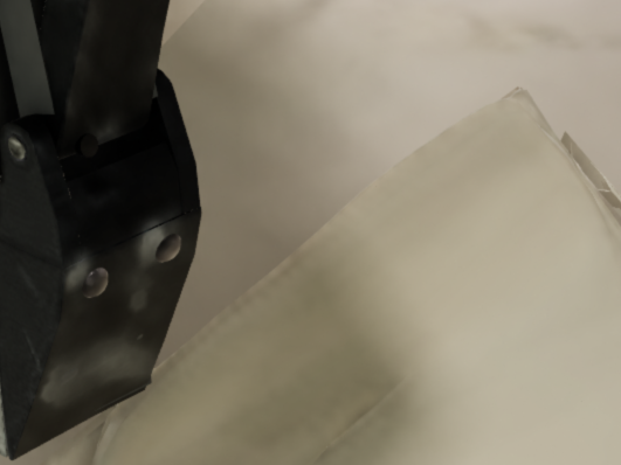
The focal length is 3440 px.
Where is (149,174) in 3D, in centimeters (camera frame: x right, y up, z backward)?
(-2.2, 0.8, -47.8)

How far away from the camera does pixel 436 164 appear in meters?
0.560

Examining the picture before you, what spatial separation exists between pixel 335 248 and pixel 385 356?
0.76 inches

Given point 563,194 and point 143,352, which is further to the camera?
point 563,194

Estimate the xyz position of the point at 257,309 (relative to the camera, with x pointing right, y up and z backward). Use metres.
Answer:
(-0.008, -0.012, -0.545)

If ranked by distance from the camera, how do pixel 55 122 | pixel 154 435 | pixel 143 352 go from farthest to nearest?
pixel 154 435 → pixel 143 352 → pixel 55 122

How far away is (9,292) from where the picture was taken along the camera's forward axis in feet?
1.579

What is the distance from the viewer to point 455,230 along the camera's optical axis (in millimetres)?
560

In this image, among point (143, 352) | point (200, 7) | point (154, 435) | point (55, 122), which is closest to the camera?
point (55, 122)

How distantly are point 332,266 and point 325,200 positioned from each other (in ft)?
0.346

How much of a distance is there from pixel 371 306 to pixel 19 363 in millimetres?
85

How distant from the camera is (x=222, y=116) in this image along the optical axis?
67.2 centimetres

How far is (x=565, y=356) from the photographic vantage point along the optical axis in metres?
0.560

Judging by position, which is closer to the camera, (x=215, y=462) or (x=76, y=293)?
(x=76, y=293)

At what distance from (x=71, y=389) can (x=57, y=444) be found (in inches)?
5.21

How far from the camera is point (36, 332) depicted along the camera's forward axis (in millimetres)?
480

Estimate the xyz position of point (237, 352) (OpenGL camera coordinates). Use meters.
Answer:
(-0.011, -0.019, -0.544)

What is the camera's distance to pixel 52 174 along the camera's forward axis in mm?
466

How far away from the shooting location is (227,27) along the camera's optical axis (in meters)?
0.687

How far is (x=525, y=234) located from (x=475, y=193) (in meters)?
0.011

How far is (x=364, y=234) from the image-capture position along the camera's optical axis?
55.4 cm

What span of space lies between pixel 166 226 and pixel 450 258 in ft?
0.291

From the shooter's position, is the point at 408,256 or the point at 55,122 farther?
the point at 408,256
